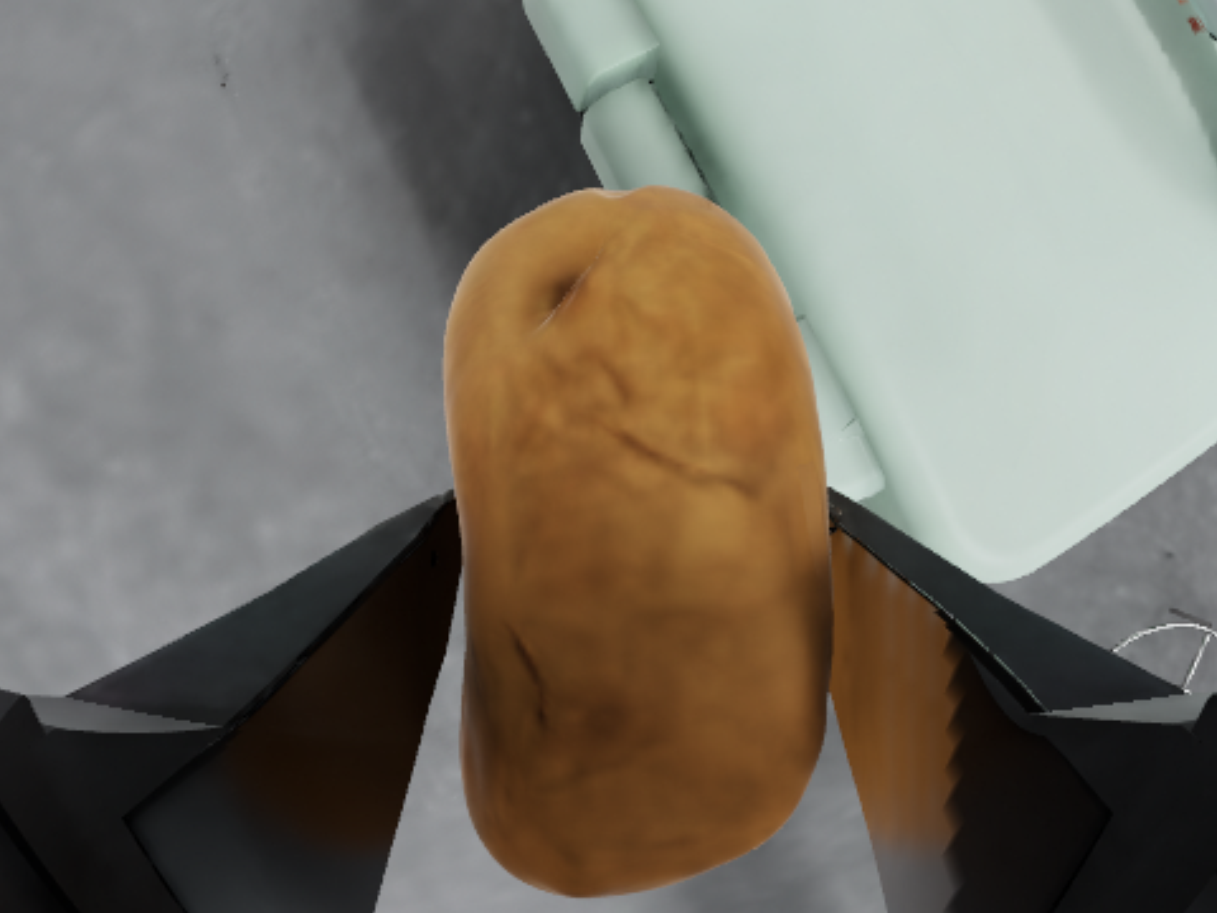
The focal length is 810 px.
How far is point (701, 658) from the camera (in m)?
0.08
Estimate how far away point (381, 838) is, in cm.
7.4
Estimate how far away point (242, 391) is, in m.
0.28
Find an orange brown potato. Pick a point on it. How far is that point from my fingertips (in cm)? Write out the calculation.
Where the fingertips would meet: at (632, 528), depth ≈ 10.9 cm
Orange brown potato: at (624, 650), depth ≈ 7.8 cm
Forward = object depth - fingertip depth = 7.8 - 10.9 = -3.1 cm
Right of the fingertips ≈ 0.0 cm
Down from the fingertips ≈ 0.7 cm
Total distance = sqrt(forward^2 + right^2 + down^2) = sqrt((-3.1)^2 + 0.0^2 + 0.7^2) = 3.2 cm
